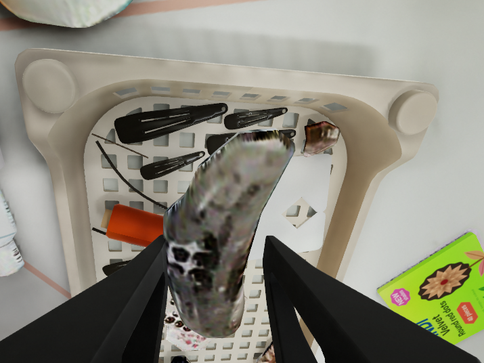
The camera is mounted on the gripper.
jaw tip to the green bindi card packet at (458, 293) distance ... 0.248 m
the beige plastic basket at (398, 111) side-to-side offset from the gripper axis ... 0.079 m to the right
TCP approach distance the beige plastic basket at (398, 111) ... 0.042 m
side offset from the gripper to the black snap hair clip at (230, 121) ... 0.008 m to the right
